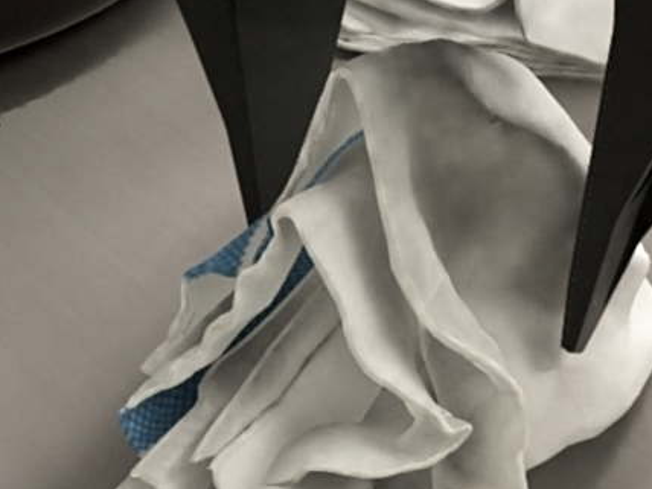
The crumpled white towel at 441,375 is at a depth of twenty-six centimetres.
Seen from the camera, the surface at 239,49 lies at a depth of twenty-eight centimetres.
Between the surface at 285,15 and the surface at 399,197, the one lying at greater depth is the surface at 285,15.
The surface at 17,310 is at a depth of thirty-nine centimetres.
From where the picture was taken, the surface at 474,60 is about thirty centimetres away.
The estimated depth of the surface at 473,210 from the camera is twenty-eight centimetres.
Along the camera's viewing axis, the surface at 540,72 is forty-six centimetres out.
